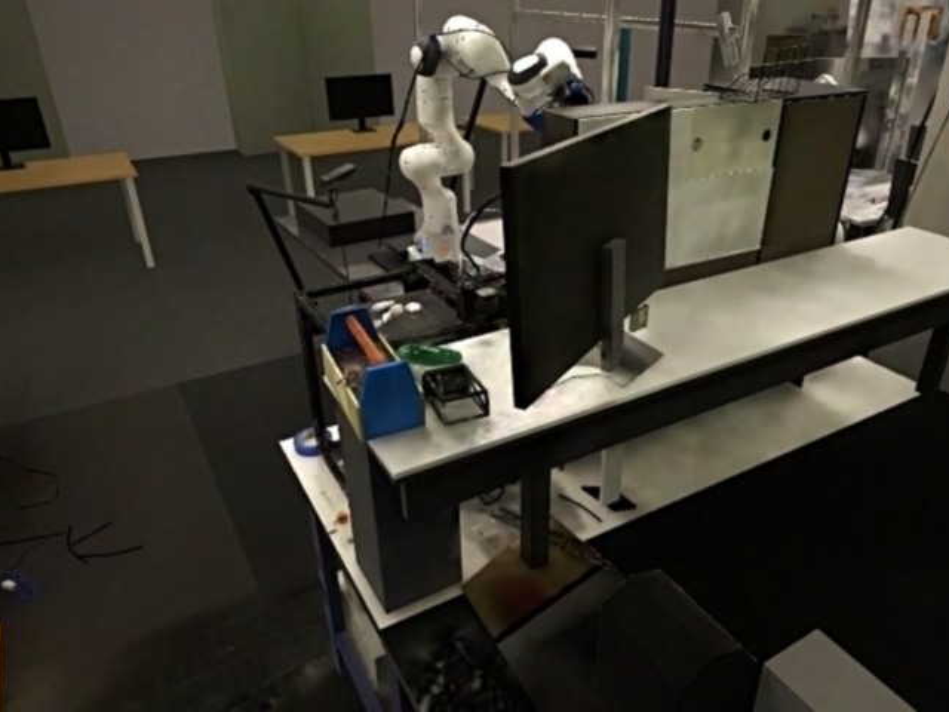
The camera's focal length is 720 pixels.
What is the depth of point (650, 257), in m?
1.482
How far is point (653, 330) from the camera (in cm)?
154.3
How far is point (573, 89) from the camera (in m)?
1.727
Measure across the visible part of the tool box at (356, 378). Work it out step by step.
Real span ≈ 13.3 cm
Edge pixels: (333, 391), (398, 357)
Span in pixels = √((398 - 333)² + (391 - 357)²) = 73 px
